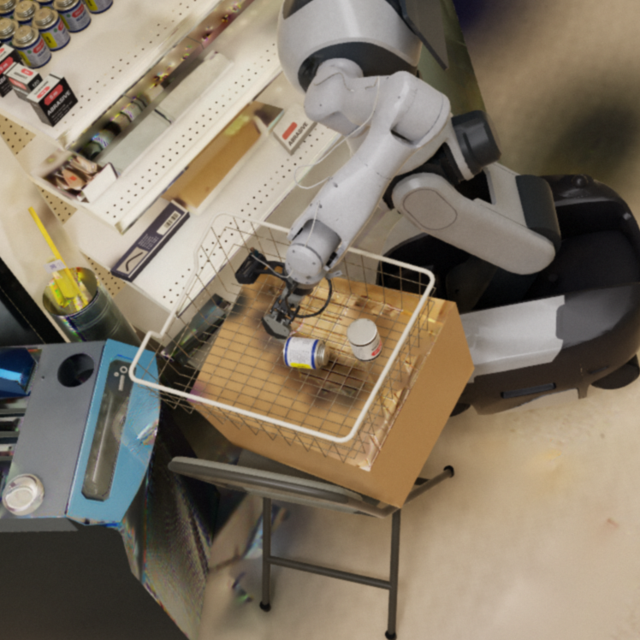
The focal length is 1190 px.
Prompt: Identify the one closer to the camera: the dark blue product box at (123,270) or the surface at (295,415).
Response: surface at (295,415)

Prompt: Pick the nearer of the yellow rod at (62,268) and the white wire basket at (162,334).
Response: white wire basket

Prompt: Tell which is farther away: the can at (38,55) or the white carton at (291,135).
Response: white carton

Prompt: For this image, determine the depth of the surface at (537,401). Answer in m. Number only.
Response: 3.18

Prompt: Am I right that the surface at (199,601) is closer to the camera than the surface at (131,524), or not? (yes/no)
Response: no

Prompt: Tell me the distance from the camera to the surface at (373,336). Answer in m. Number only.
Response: 2.55

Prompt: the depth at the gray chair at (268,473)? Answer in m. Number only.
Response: 2.49

